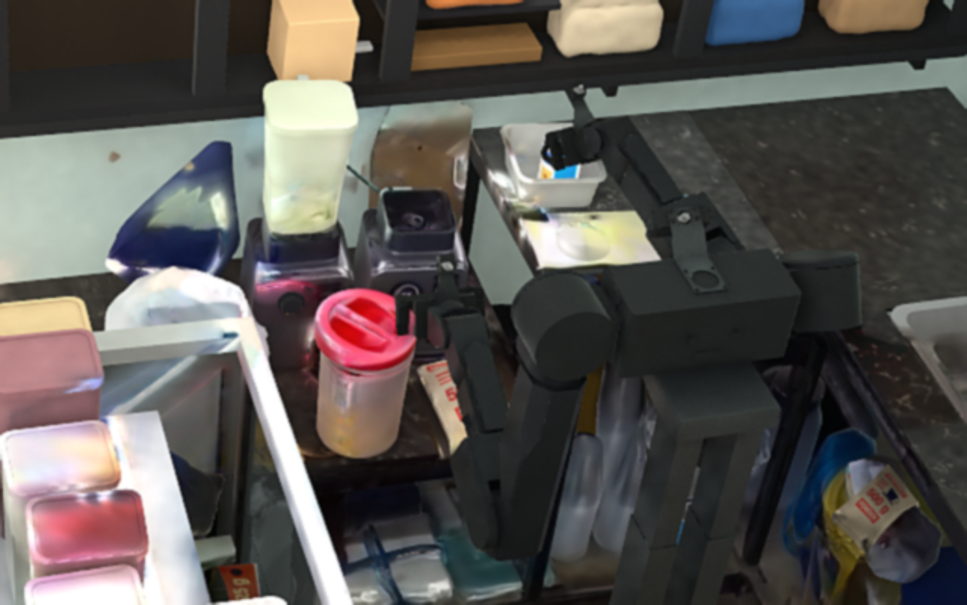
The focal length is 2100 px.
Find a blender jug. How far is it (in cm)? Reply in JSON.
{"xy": [292, 147], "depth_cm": 335.9}
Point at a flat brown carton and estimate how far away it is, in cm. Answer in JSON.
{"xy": [466, 53], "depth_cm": 359.9}
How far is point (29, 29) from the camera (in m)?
3.40
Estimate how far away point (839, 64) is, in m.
3.86
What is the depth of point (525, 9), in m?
3.57
